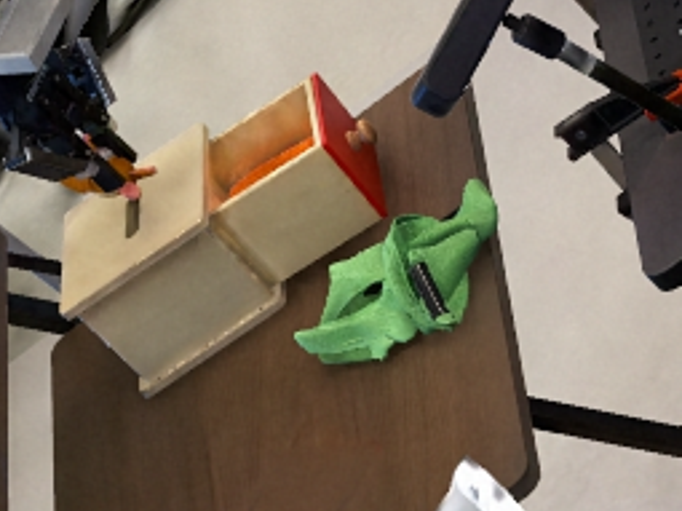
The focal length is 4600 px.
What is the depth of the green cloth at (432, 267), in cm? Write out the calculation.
Real span ~ 17.5 cm
Edge pixels: (314, 353), (497, 221)
Apparent span = sqrt((497 - 314)**2 + (353 - 221)**2) = 226 px
Distance = focal length * real span / apparent span = 4600 * 17.5 / 226 = 356.2 cm
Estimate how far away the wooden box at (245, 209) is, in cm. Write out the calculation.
Real span ~ 28.2 cm
Edge pixels: (85, 321), (371, 123)
Apparent span = sqrt((371 - 85)**2 + (321 - 123)**2) = 348 px
Distance = focal length * real span / apparent span = 4600 * 28.2 / 348 = 372.8 cm
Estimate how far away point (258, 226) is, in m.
3.709
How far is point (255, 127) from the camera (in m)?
3.785
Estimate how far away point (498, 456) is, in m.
3.338
